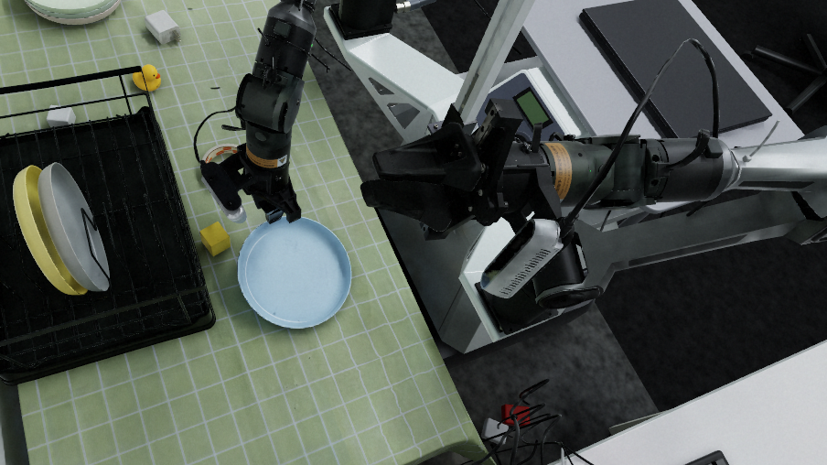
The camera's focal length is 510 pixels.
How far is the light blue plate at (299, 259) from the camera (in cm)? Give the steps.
Actual size: about 18.3 cm
Edge pixels: (237, 272), (351, 272)
Apparent size = 351 - 237 = 114 px
Depth = focal length * actual size / apparent size = 510 * 18.3 / 114 = 81.9 cm
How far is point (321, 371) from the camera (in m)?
0.794
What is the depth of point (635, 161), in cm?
43.9
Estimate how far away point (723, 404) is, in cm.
78.4
